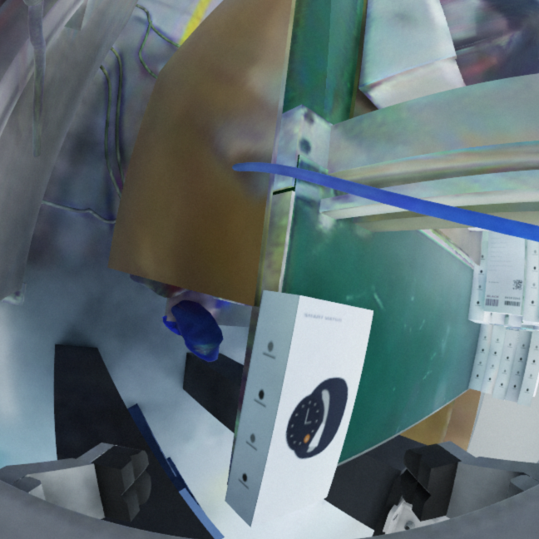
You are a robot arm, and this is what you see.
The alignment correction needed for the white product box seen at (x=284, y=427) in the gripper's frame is 5 mm to the right and 18 mm down.
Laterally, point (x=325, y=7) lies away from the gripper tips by 60 mm to the right.
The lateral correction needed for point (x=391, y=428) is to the right.
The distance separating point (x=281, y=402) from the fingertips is 89 mm.
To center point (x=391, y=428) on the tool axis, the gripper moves 150 mm to the right and 96 mm down.
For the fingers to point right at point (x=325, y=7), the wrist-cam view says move up.
